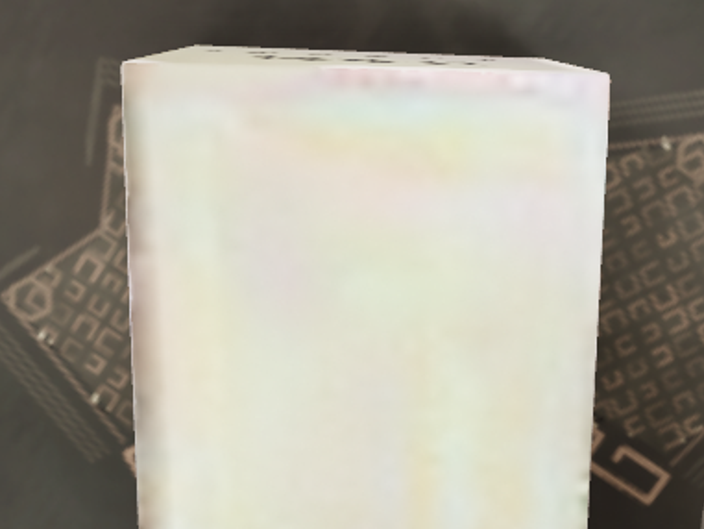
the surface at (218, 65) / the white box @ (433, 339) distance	4.3 centimeters
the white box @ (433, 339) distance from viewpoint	15.3 centimeters
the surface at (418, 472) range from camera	15.7 centimeters
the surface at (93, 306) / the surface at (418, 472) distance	8.1 centimeters
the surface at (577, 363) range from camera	15.4 centimeters
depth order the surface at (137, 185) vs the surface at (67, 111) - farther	The surface at (67, 111)
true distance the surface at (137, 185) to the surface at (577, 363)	5.9 centimeters
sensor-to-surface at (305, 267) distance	15.1 centimeters
